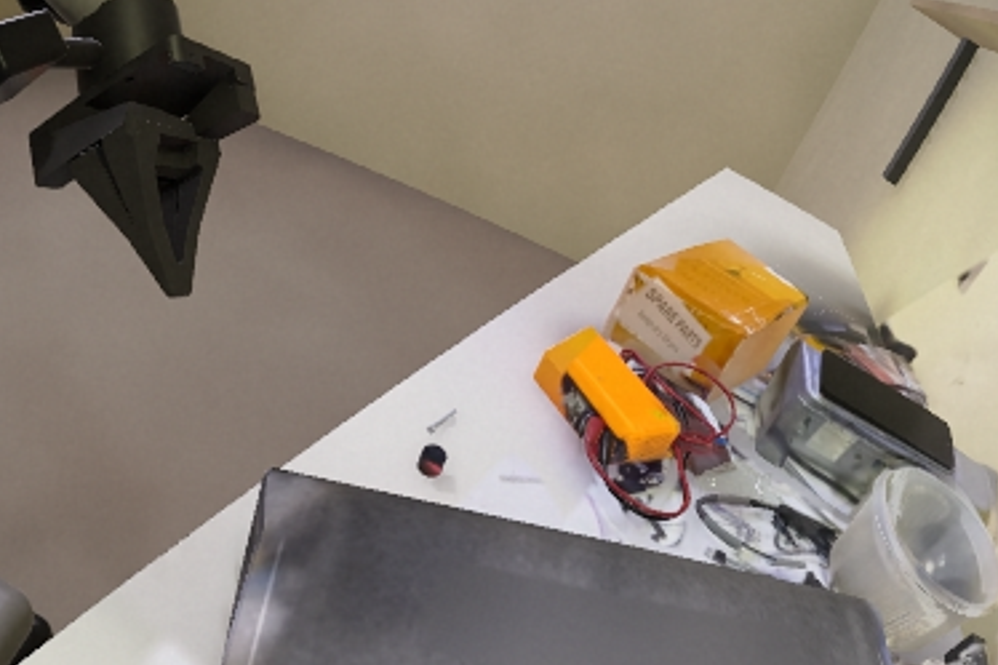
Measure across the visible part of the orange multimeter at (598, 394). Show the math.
Actual span: about 12.2 cm
Edge pixels: (553, 344), (652, 456)
Span in pixels = sqrt((652 - 553)^2 + (456 - 344)^2) = 149 px
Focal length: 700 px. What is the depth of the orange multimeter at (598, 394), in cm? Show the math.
Distance from the camera = focal length * actual span / span in pixels = 700 * 12.2 / 149 = 57.3 cm
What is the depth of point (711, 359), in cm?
61.0
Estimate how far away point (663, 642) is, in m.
0.312
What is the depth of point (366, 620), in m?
0.268
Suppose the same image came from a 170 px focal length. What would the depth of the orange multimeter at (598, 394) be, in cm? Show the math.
Distance from the camera = focal length * actual span / span in pixels = 170 * 12.2 / 149 = 13.9 cm
